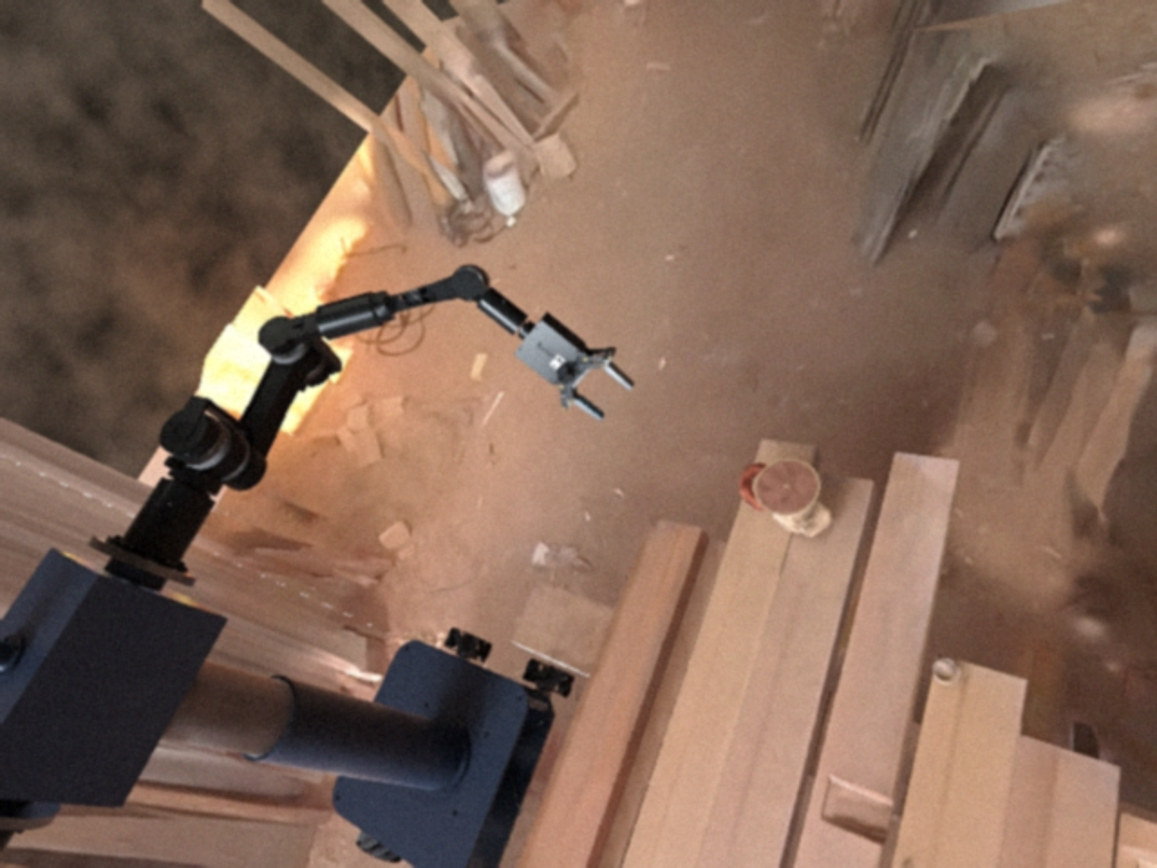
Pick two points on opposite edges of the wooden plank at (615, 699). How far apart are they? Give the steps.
True size: about 11.1 cm
Endpoints: (584, 688), (650, 713)
Size in the image = sqrt((650 - 584)^2 + (713 - 688)^2) = 71 px
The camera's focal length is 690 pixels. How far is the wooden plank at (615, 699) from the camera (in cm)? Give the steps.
Distance = focal length * true size / size in the image = 690 * 11.1 / 71 = 107.9 cm
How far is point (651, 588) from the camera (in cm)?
113.8
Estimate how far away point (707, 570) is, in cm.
116.4
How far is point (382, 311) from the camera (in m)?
1.253
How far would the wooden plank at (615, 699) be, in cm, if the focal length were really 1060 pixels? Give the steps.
Distance = focal length * true size / size in the image = 1060 * 11.1 / 71 = 165.7 cm
